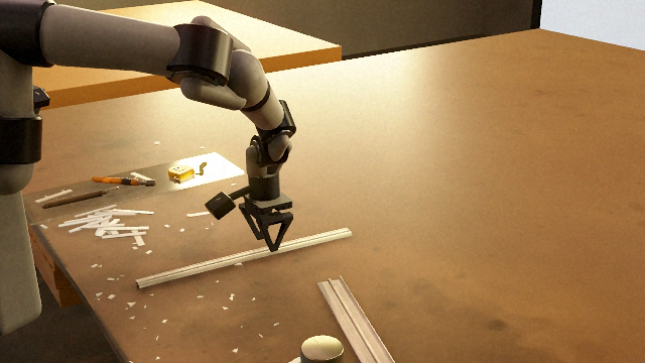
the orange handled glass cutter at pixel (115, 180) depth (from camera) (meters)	1.74
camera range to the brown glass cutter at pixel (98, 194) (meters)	1.68
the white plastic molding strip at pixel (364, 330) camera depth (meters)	1.19
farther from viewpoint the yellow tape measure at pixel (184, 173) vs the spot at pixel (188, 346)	yellow tape measure at pixel (184, 173)
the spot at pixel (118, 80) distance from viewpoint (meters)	2.56
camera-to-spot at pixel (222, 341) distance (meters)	1.18
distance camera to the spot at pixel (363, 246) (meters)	1.46
